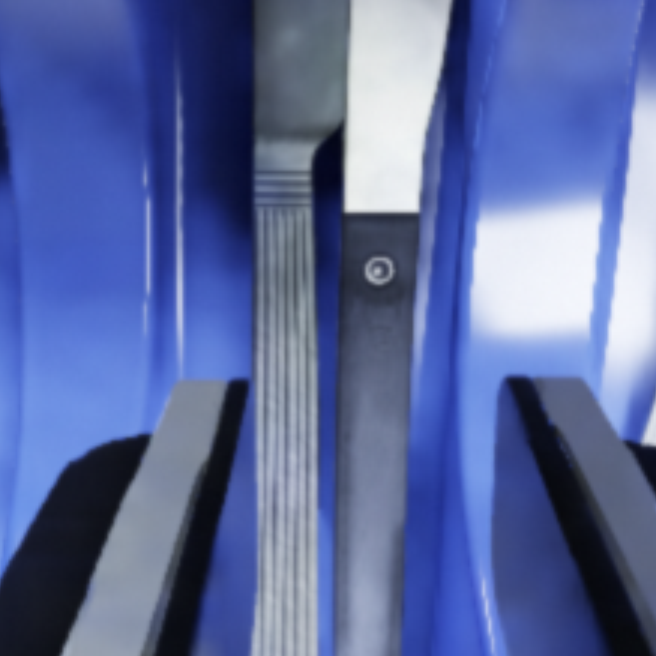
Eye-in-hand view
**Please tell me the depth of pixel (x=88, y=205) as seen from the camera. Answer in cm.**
12.2 cm

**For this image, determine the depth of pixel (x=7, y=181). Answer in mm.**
125 mm

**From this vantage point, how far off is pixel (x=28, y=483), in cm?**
12.9 cm

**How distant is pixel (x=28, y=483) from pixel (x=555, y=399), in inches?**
3.6 in

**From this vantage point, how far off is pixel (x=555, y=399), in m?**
0.065 m

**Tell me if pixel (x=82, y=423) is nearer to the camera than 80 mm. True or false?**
False

